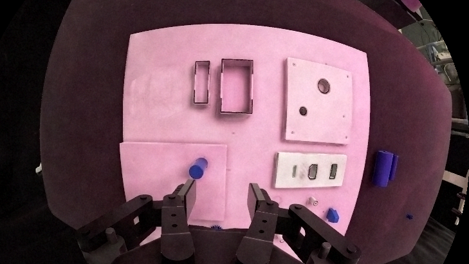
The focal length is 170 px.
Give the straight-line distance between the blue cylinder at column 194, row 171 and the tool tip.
About 4.3 cm
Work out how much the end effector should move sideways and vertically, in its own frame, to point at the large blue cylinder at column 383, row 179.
26.9 cm to the right and 1.8 cm down
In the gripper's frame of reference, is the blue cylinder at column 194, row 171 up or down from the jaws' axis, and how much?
1.1 cm up
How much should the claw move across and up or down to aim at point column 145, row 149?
10.2 cm to the left and 2.8 cm up
